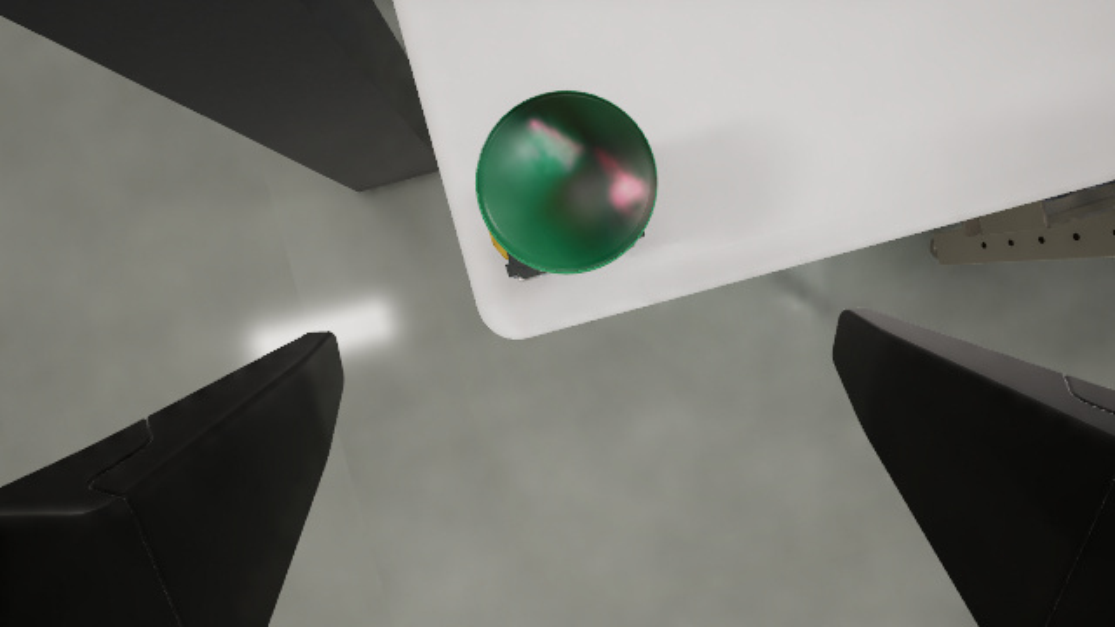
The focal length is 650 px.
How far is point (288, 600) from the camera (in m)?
1.034
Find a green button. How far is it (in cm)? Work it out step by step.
Pixel: (533, 178)
Edge pixels: (537, 95), (595, 269)
Apparent size = √((595 - 537)² + (269 - 95)²) = 183 px
Real size ≈ 3.8 cm
Depth = focal length × real size / apparent size = 650 × 3.8 / 183 = 13.5 cm
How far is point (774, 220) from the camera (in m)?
0.220
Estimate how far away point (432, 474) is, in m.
1.029
